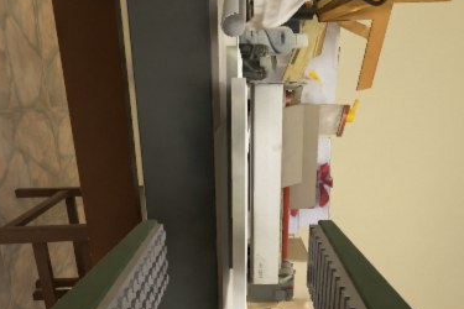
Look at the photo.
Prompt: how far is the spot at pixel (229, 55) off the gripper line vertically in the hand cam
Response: 69 millimeters up.

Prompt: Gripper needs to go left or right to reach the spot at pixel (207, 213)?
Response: Left.

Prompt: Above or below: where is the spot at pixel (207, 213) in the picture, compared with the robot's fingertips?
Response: Above.

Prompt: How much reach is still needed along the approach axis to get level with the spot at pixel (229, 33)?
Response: 21 millimeters.

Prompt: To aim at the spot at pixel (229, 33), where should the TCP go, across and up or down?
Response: 3 millimeters left / 70 millimeters up.

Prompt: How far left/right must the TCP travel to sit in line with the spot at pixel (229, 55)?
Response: 5 millimeters left.

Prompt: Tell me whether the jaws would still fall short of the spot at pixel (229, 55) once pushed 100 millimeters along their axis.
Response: No.

